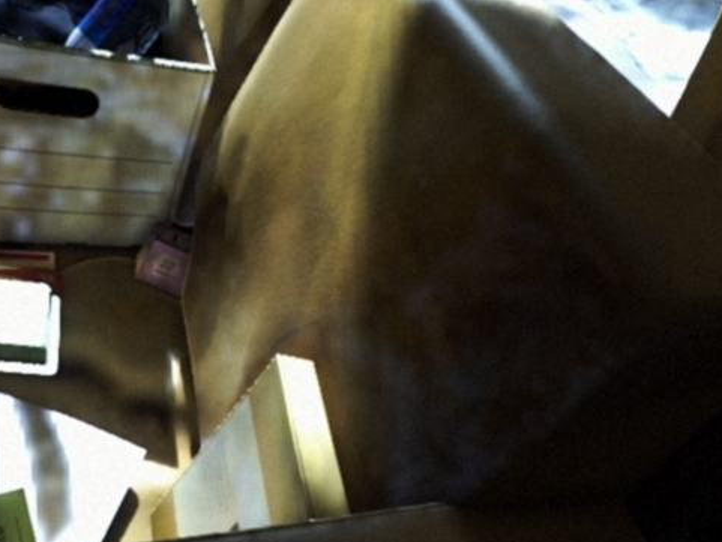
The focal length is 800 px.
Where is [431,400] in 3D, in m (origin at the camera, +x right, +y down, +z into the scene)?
(0.042, 0.077, 0.469)

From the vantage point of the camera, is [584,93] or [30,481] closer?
[584,93]

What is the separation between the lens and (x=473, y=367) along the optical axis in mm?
456

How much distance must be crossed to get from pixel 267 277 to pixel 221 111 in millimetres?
327

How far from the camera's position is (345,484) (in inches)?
20.04

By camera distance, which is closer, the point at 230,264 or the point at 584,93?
the point at 584,93

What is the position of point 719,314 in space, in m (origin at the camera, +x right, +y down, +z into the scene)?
(0.177, 0.022, 0.391)

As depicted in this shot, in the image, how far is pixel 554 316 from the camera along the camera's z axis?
0.43 metres

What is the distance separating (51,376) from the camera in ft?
2.47

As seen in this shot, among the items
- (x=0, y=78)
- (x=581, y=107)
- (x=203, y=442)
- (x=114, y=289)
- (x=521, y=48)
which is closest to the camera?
(x=581, y=107)

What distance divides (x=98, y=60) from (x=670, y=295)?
62.1cm

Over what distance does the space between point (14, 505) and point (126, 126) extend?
58.8 centimetres

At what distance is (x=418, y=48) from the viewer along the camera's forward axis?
0.60m

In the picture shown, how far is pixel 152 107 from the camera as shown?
0.86 meters

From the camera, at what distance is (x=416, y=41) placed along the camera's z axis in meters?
0.60

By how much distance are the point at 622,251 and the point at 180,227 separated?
730 mm

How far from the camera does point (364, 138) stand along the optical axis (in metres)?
0.61
